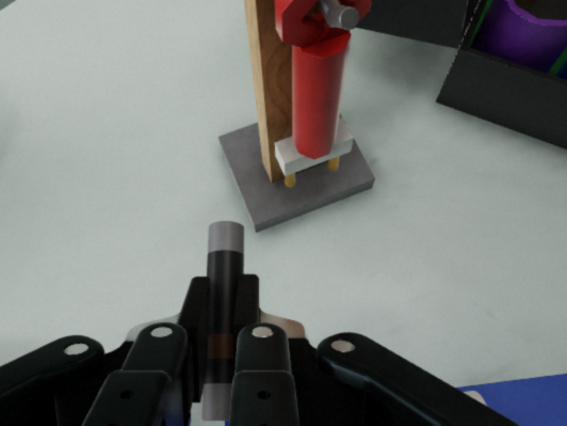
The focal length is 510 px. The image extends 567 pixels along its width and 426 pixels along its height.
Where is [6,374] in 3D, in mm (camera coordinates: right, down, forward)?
(-57, 33, 104)

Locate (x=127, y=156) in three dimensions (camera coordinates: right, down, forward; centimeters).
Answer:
(-9.5, -3.4, 30.9)

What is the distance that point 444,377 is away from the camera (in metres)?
0.259

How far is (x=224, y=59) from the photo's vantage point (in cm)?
33.5

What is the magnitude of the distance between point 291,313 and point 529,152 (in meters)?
0.168

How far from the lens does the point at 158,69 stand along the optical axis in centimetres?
33.3

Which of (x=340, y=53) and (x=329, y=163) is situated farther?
(x=329, y=163)

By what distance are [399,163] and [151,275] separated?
15.6cm

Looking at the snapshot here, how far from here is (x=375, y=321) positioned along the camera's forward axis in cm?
27.0

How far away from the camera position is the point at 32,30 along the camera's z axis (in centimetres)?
34.7

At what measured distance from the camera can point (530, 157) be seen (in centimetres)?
30.4

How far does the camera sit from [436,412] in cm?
9.5

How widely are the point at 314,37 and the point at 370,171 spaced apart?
133 mm

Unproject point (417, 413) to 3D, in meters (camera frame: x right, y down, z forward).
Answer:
(0.025, 0.037, 0.097)

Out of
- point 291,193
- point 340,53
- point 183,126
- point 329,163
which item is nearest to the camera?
point 340,53

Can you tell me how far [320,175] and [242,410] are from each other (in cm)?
21.0

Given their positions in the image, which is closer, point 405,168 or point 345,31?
point 345,31

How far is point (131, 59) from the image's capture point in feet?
1.103

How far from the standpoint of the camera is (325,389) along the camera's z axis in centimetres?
11.4

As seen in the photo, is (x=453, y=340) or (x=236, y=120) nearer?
(x=453, y=340)

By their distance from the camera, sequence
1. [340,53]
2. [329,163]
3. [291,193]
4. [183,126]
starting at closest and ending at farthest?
[340,53] → [329,163] → [291,193] → [183,126]

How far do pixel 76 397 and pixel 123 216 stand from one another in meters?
0.194

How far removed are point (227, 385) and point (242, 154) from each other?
16.9 centimetres
